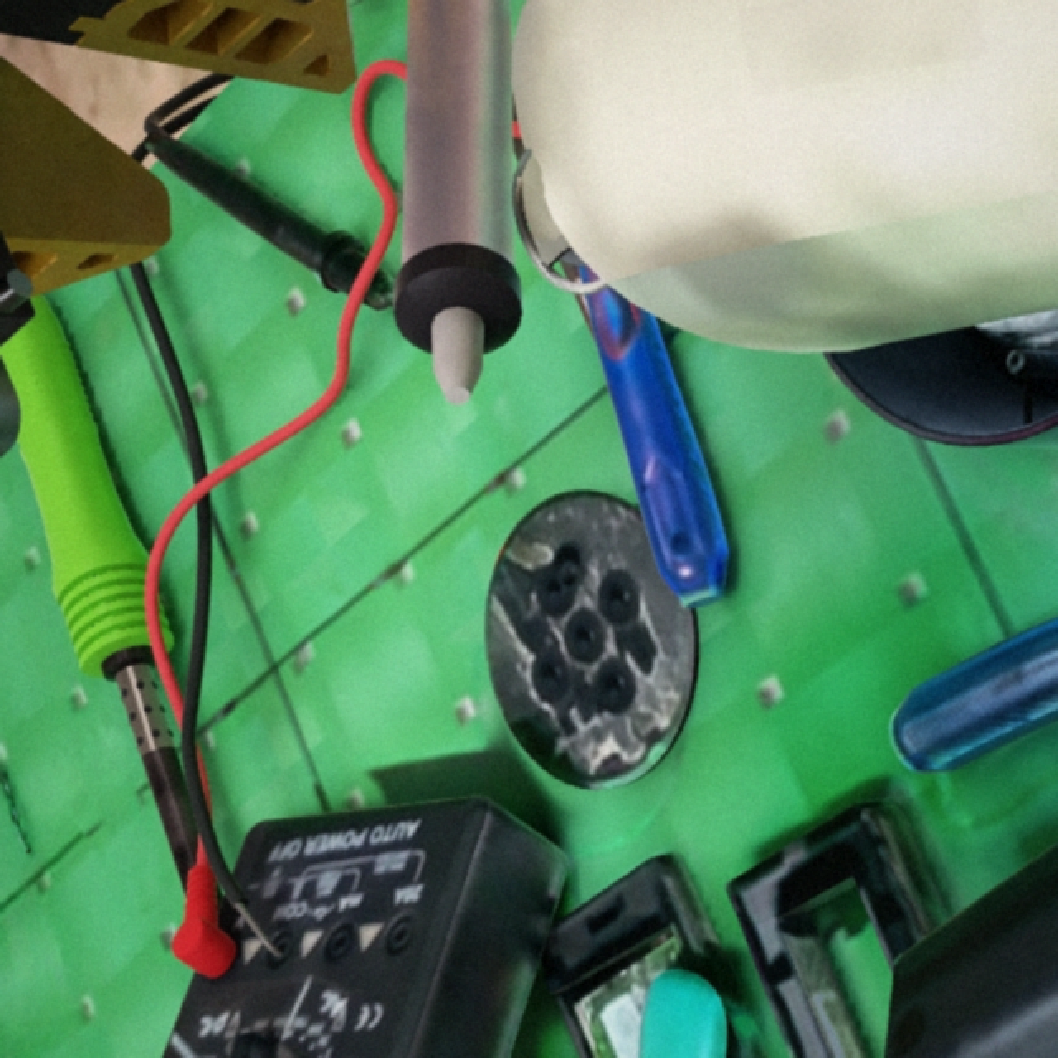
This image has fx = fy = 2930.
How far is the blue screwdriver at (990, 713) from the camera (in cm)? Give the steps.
Actual size ~ 2.0 cm
Edges: (963, 659), (1006, 745)
Size in the image = sqrt((1006 - 963)**2 + (745 - 659)**2) = 96 px
Depth = focal length * actual size / size in the image = 2930 * 2.0 / 96 = 61.0 cm
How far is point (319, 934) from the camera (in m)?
0.70
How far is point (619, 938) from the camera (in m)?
0.68
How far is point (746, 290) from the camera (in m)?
0.35
